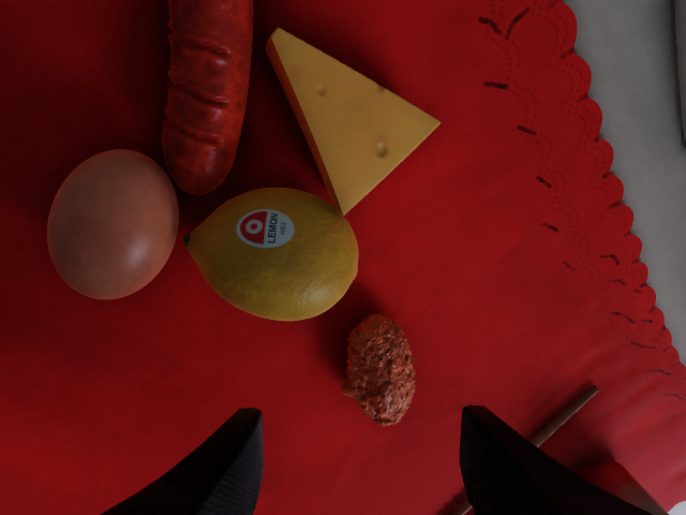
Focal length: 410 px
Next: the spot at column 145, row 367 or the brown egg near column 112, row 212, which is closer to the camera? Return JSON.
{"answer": "brown egg near column 112, row 212"}
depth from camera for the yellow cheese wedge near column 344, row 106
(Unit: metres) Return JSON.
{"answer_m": 0.147}
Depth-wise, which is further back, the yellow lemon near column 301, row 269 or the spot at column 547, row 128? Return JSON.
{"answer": "spot at column 547, row 128"}
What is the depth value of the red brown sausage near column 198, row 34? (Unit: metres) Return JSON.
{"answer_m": 0.129}
